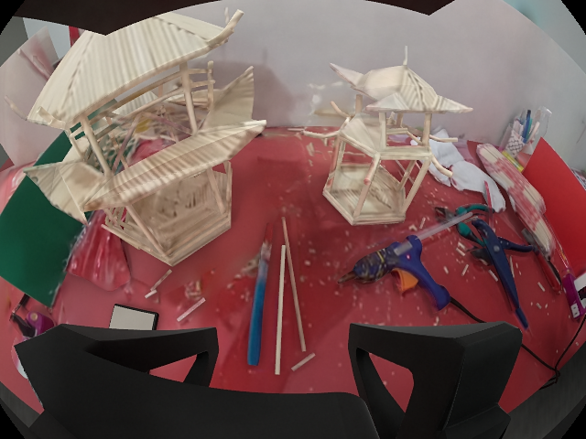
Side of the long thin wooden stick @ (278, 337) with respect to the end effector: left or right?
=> left
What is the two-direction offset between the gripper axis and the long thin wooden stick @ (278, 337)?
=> 0.4 inches left, then 2.8 inches down
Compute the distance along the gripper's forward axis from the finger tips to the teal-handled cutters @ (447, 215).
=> 9.2 inches
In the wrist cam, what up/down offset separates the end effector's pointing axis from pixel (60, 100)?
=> 6.0 inches up
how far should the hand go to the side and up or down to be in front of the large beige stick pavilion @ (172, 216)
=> 7.0 inches left, then 2.4 inches up
